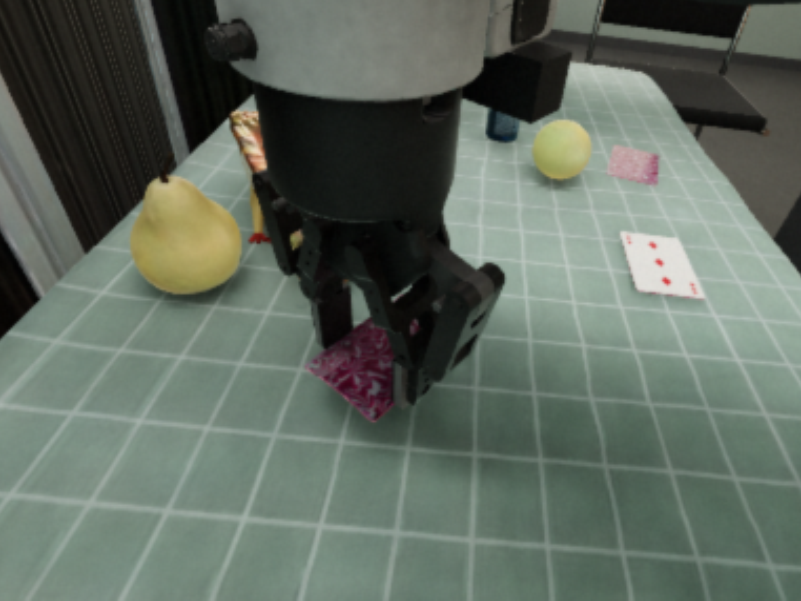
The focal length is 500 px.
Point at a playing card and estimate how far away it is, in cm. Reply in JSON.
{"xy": [673, 274], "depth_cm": 43.3}
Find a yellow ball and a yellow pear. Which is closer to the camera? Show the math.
Yellow ball: at (551, 143), depth ≈ 51.4 cm
Yellow pear: at (171, 238), depth ≈ 32.4 cm
Depths: 32.4 < 51.4
Answer: yellow pear
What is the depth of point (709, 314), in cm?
40.1
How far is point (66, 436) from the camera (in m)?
0.269
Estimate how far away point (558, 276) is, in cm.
42.3
